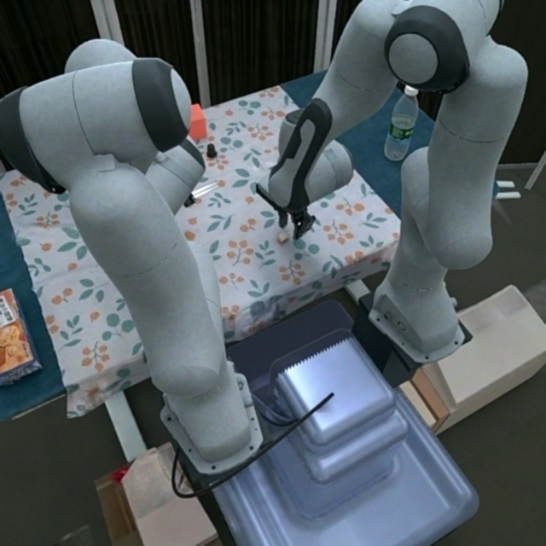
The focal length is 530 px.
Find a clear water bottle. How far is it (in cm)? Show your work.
Pixel: (401, 124)
Edge pixels: (390, 124), (412, 130)
Span in the image = √((412 - 390)² + (130 - 124)²) = 23 px
Physical span ≈ 6.3 cm
Depth = focal length × physical span / span in the image = 530 × 6.3 / 23 = 145.2 cm
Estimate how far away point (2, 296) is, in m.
1.18
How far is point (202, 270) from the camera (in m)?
0.82
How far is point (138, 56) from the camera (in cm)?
165.6
